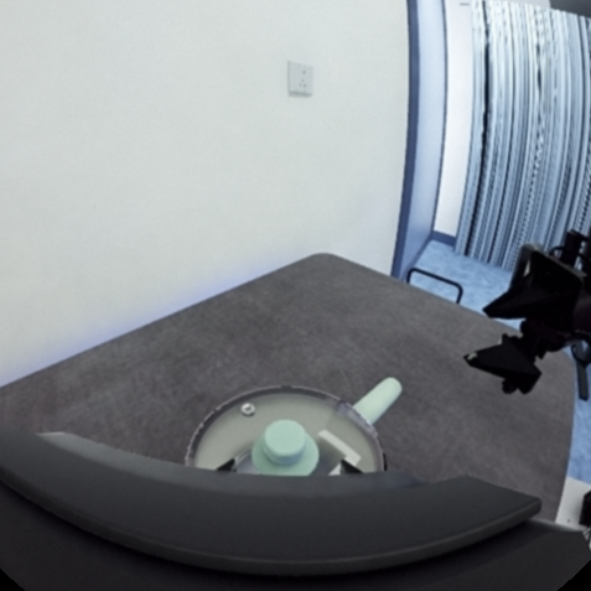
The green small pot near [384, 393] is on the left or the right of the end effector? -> right
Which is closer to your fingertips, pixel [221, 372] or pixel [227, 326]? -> pixel [221, 372]
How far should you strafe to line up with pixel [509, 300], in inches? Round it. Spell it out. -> seven inches right
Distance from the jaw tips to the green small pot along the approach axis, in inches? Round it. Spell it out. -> five inches
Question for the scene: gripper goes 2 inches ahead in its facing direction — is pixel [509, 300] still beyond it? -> no
